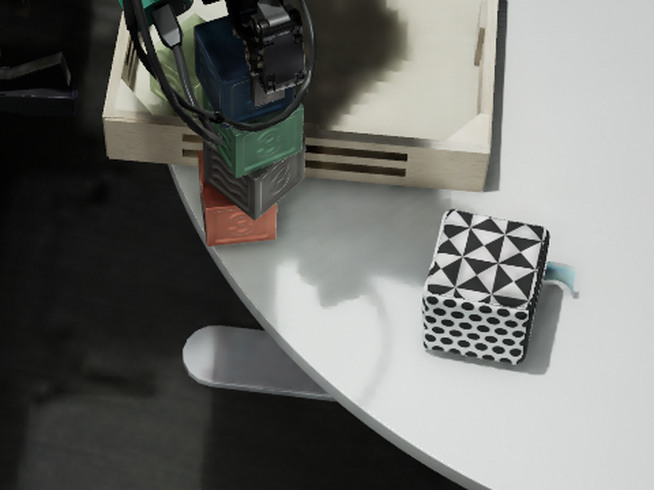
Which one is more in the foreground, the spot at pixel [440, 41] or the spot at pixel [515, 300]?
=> The spot at pixel [515, 300].
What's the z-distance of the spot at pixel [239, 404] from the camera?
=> Its depth is about 2.10m.
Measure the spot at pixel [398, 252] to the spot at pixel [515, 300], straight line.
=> About 0.14m apart.
